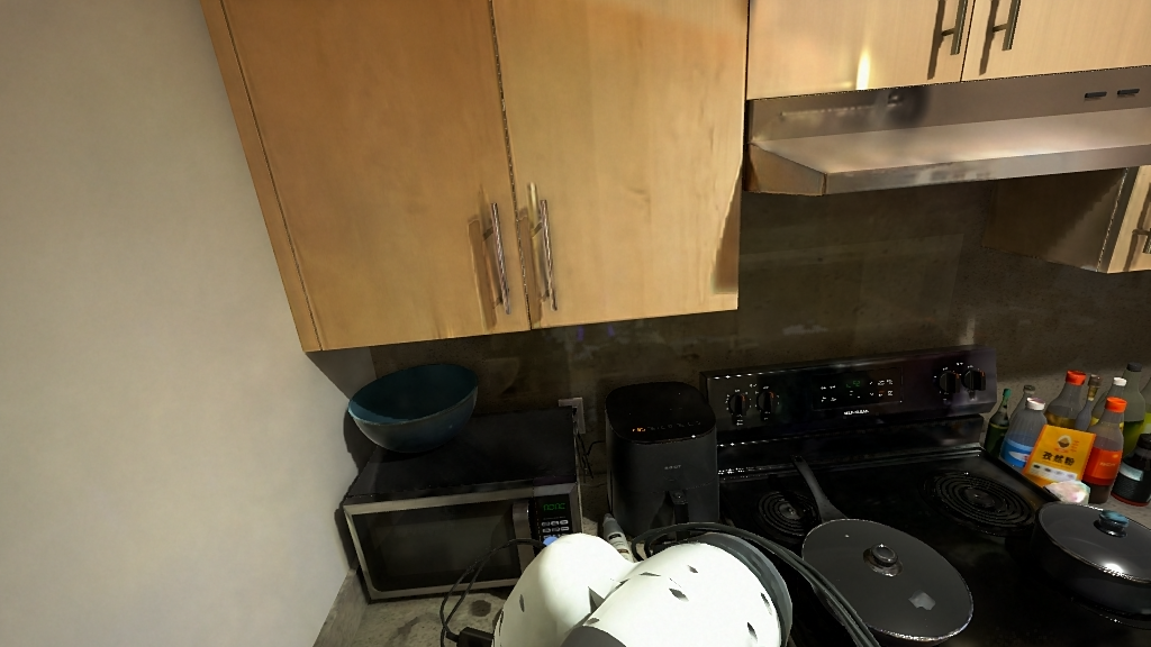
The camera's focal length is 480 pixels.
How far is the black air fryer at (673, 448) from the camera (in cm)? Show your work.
True size ≈ 25.8 cm
Edges: (607, 450), (717, 447)
Size in the image = √((717 − 607)² + (450 − 447)²) = 110 px
Depth = focal length × true size ÷ size in the image = 480 × 25.8 ÷ 110 = 112.6 cm
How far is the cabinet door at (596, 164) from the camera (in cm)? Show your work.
True size ≈ 41.3 cm
Edges: (511, 164), (742, 164)
Size in the image = 742 − 511 = 231 px
Depth = focal length × true size ÷ size in the image = 480 × 41.3 ÷ 231 = 85.8 cm
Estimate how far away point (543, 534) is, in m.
1.00
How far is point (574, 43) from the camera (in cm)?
77.6
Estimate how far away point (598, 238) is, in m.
0.89
